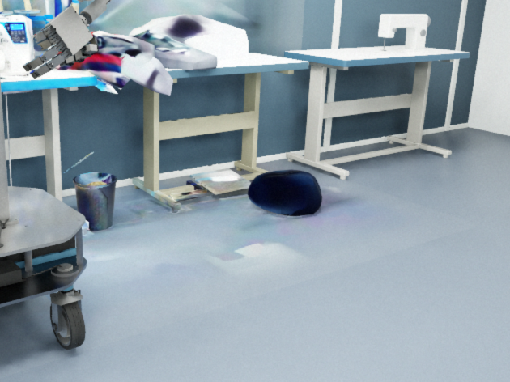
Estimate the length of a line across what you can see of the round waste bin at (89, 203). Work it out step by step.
Actual size ~ 28.9 cm
Edges: (95, 172), (95, 230)
Size in pixels = 230 - 172 = 58 px
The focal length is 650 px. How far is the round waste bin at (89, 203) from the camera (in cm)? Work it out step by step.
Depth = focal length * actual size / size in pixels = 650 * 28.9 / 58 = 323.9 cm
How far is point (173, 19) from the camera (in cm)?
328.1
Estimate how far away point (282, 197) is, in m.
3.214
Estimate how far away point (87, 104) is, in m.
3.432
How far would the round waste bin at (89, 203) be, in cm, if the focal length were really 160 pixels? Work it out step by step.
Depth = focal length * actual size / size in pixels = 160 * 28.9 / 58 = 79.7 cm
